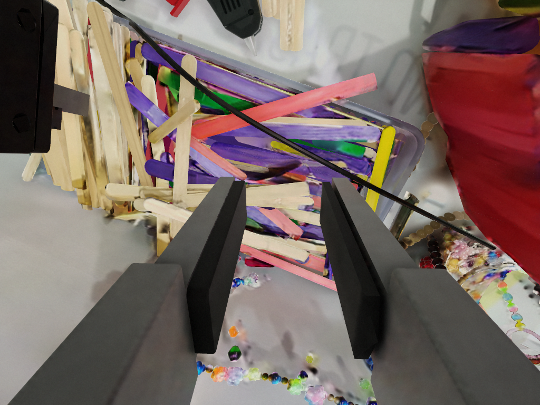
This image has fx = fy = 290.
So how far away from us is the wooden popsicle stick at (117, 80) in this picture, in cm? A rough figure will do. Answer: The wooden popsicle stick at (117, 80) sits about 19 cm away.
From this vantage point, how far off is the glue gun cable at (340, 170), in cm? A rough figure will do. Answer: Close to 20 cm.
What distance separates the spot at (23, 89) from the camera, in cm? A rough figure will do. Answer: Roughly 8 cm from the viewpoint.
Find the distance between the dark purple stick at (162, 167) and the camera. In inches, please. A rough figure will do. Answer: Looks like 8 in.
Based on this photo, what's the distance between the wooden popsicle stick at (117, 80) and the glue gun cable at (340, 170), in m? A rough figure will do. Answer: Around 0.16 m, point to point.
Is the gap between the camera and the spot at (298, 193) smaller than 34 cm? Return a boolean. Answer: true
